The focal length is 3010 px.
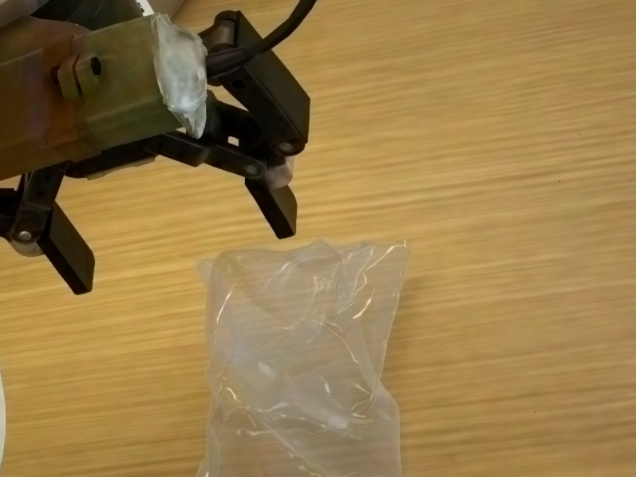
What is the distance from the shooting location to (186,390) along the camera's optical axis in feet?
4.551

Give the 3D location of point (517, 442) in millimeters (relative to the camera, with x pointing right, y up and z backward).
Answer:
(87, -88, -1308)

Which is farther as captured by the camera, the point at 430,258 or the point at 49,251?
the point at 430,258

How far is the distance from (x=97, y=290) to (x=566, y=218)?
0.232 metres

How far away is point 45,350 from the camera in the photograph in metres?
1.429

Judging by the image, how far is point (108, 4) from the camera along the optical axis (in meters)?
1.123

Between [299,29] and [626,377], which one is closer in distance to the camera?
[626,377]

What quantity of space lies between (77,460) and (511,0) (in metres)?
0.300

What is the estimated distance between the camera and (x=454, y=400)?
133.1 cm

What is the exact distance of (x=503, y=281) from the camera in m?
1.354

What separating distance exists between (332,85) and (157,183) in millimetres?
97

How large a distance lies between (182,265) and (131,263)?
0.028 metres

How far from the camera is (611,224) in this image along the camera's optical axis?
1.349 metres

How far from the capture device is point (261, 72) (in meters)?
1.152

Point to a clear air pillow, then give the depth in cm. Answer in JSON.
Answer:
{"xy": [316, 414], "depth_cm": 127.5}

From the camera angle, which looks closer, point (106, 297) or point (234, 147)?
point (234, 147)

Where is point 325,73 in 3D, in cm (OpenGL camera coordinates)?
(0.3, 7.9, -145.4)

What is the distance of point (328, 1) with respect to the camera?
1.477m
